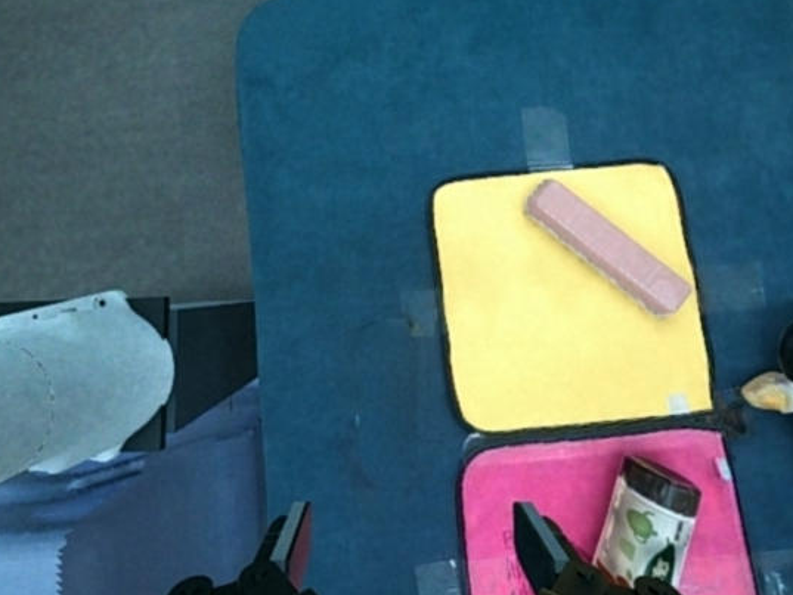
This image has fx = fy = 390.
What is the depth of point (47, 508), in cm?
45.8
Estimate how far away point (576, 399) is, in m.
0.430
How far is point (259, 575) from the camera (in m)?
0.117
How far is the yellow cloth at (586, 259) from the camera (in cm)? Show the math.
Actual size ≈ 36.3 cm
Endpoints: (556, 110), (620, 420)
Size in the image = √((620 − 556)² + (420 − 110)²) = 317 px
Distance = focal length × actual size / size in the image = 390 × 36.3 / 317 = 44.7 cm
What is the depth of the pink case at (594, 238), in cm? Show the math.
Actual size ≈ 19.7 cm
Endpoints: (533, 190), (680, 306)
Size in the image = √((680 − 533)² + (306 − 190)²) = 187 px
Distance = focal length × actual size / size in the image = 390 × 19.7 / 187 = 41.1 cm
